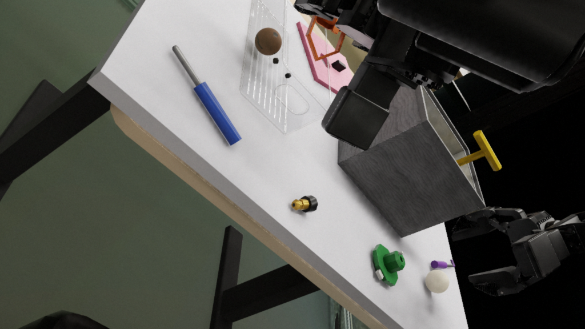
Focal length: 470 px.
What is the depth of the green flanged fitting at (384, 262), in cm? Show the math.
True size ≈ 4.3 cm
Opposite edges: (372, 256), (399, 270)
Size in pixels = √((399 - 372)² + (270 - 256)²) = 30 px
Depth = focal length × true size / size in pixels = 470 × 4.3 / 30 = 67.4 cm
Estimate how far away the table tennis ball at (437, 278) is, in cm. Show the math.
True size ≈ 4.0 cm
Opposite edges: (437, 269), (437, 293)
Size in pixels = 293 - 269 = 24 px
Depth = focal length × true size / size in pixels = 470 × 4.0 / 24 = 78.3 cm
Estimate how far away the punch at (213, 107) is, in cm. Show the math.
True size ≈ 11.6 cm
Opposite edges: (173, 45), (236, 142)
Size in pixels = √((236 - 173)² + (142 - 45)²) = 116 px
Depth = focal length × true size / size in pixels = 470 × 11.6 / 116 = 47.0 cm
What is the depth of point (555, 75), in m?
0.267
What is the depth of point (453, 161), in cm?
69.4
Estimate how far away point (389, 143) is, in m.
0.685
